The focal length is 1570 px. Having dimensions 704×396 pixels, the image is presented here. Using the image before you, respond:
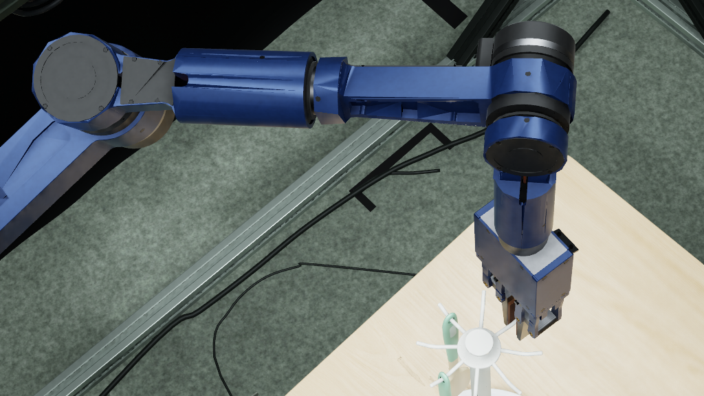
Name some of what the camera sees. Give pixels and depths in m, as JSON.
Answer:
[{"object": "white stand", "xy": [485, 349], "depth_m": 1.431}]

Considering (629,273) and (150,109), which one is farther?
(629,273)

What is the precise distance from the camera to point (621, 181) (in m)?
2.646

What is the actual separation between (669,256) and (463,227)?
0.733m

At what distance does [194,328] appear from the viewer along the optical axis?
258.6 centimetres

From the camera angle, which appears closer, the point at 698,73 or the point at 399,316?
the point at 399,316

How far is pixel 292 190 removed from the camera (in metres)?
2.645

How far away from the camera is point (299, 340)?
8.401 ft

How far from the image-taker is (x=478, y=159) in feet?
8.818

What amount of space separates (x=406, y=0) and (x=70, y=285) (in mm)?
792

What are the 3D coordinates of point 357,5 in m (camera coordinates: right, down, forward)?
(0.011, -0.349, 2.856)

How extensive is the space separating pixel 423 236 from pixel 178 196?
429mm

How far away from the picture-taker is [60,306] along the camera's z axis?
8.614ft

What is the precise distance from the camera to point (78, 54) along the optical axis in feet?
4.068

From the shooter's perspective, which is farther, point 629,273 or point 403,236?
point 403,236

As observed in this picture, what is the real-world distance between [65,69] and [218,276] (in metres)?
1.396

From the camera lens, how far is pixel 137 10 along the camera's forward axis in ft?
8.140

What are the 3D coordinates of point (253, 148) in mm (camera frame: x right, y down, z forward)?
(-172, -87, 2736)
